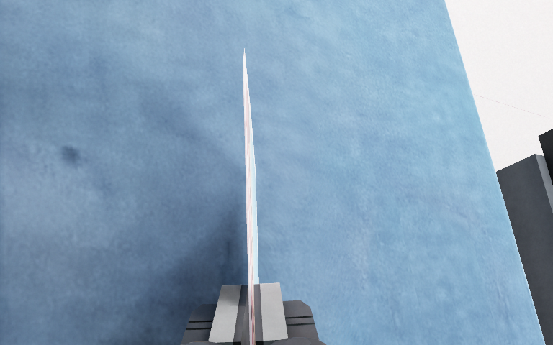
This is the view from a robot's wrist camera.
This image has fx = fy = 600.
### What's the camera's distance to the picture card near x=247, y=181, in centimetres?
16.3 cm or so.

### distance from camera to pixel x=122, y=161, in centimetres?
Roughly 22.9 cm.

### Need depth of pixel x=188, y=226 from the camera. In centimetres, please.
Depth: 23.4 cm.

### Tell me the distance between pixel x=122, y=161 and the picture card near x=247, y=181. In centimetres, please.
Looks like 8.4 cm.

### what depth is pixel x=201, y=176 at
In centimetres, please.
Its depth is about 24.6 cm.

